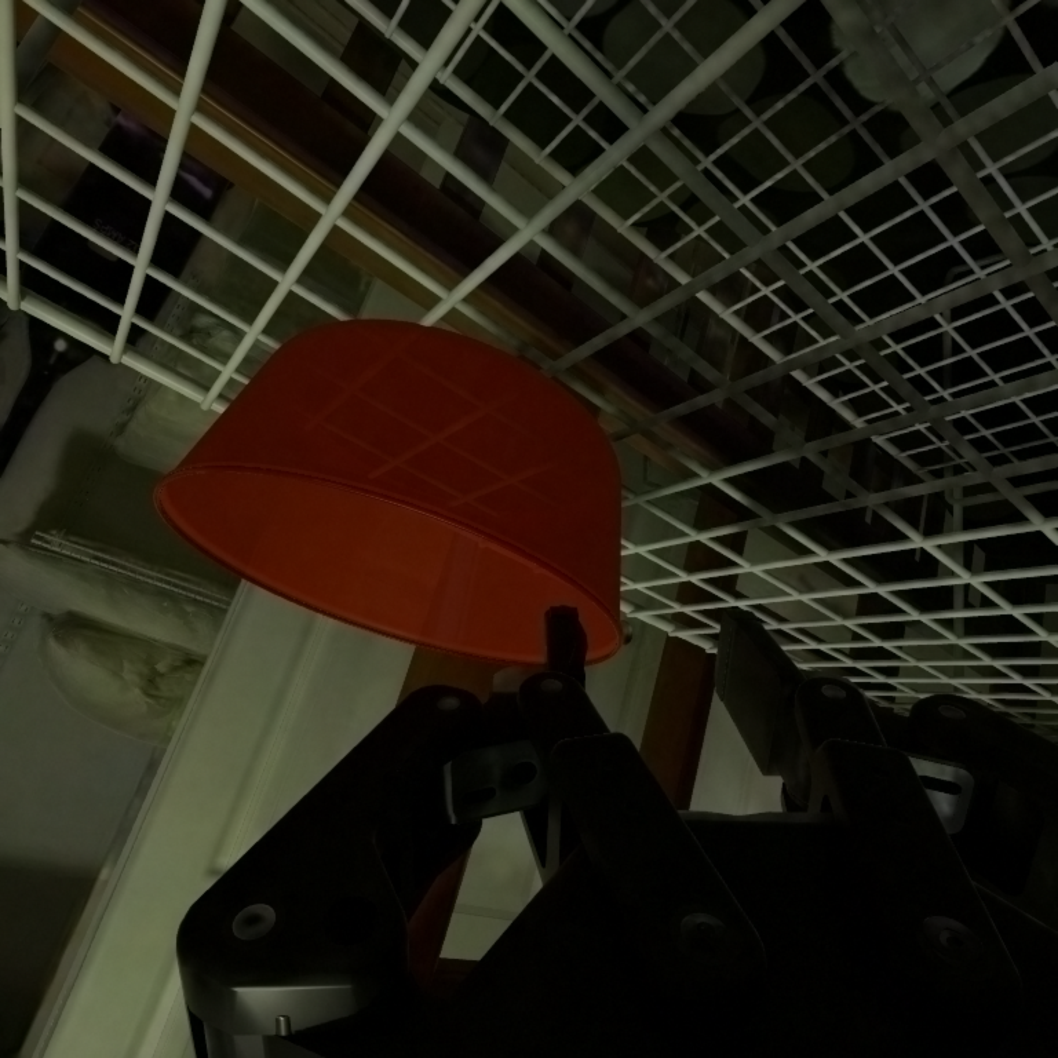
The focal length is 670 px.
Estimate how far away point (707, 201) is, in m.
0.102
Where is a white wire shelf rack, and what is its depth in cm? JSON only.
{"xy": [765, 116], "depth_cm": 27.5}
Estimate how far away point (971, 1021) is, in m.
0.062
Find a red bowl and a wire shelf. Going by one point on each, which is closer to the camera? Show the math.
Red bowl: at (411, 531), depth ≈ 23.4 cm
Wire shelf: at (28, 54), depth ≈ 18.5 cm
Depths: 18.5 < 23.4
Closer to the camera: wire shelf
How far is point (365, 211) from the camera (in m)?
0.448
